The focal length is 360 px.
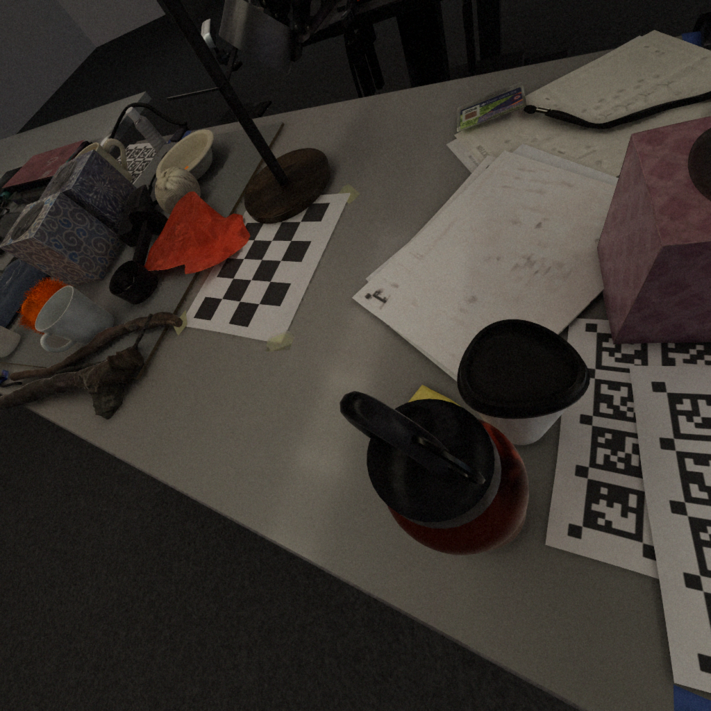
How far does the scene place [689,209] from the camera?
0.758ft

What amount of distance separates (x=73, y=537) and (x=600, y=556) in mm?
1870

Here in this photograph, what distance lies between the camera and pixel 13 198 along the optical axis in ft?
3.889

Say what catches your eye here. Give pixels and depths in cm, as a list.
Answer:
- stand (271, 189): 64.0 cm
- black lanyard ribbon (561, 117): 46.6 cm
- grey patterned tissue box (59, 228): 67.0 cm

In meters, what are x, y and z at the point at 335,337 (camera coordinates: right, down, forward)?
(-0.025, -0.023, 0.457)

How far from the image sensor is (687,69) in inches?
17.18

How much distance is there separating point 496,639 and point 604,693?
0.227 feet

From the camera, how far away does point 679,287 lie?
25.7 cm

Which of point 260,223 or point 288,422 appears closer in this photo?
point 288,422

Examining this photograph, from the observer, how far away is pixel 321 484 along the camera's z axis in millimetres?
377

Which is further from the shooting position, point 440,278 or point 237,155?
point 237,155

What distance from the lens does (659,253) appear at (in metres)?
0.233

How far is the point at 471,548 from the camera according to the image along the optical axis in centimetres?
14.8

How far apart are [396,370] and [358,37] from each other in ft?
2.602

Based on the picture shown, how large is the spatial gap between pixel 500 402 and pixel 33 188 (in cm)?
157.1

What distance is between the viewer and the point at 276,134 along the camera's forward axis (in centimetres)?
74.6

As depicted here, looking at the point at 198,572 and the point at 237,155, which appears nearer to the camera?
the point at 237,155

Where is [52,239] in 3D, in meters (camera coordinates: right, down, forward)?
(-0.560, -0.215, 0.658)
